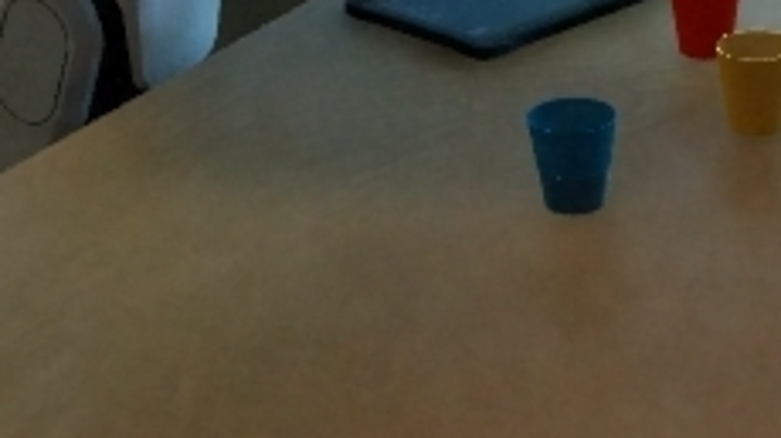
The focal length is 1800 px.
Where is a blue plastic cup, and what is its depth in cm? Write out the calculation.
Position in the image: (582, 147)
Edges: (572, 99), (572, 213)
Apparent size = 213 − 99 = 114 px
True size ≈ 10.7 cm
Depth = focal length × true size / apparent size = 1800 × 10.7 / 114 = 168.9 cm
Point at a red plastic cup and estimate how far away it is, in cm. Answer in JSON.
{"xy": [704, 1], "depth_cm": 188.7}
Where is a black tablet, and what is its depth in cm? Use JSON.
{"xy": [477, 8], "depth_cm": 206.5}
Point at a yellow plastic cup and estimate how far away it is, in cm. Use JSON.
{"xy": [755, 79], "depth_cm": 169.5}
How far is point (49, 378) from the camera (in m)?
1.37
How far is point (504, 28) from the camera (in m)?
2.00
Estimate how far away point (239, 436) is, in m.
1.28
